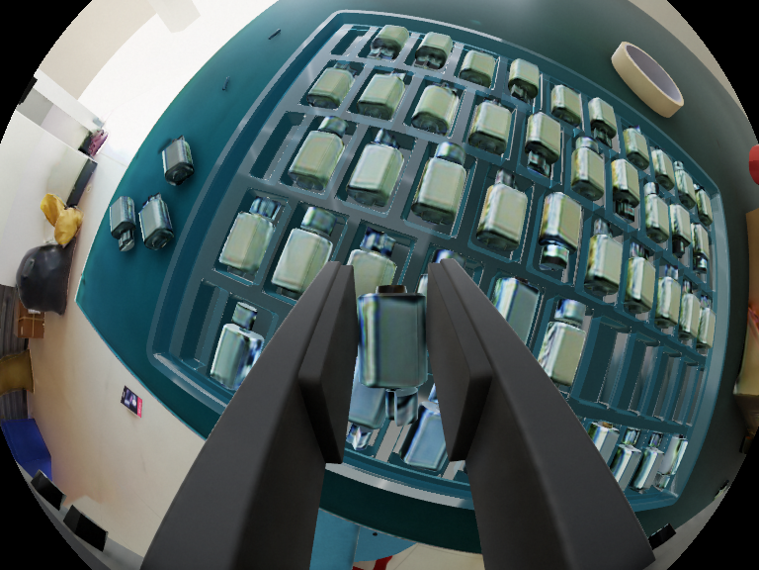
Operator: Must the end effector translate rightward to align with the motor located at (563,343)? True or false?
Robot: true
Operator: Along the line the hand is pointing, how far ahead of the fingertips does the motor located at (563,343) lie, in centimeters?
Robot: Looks like 1.5cm.
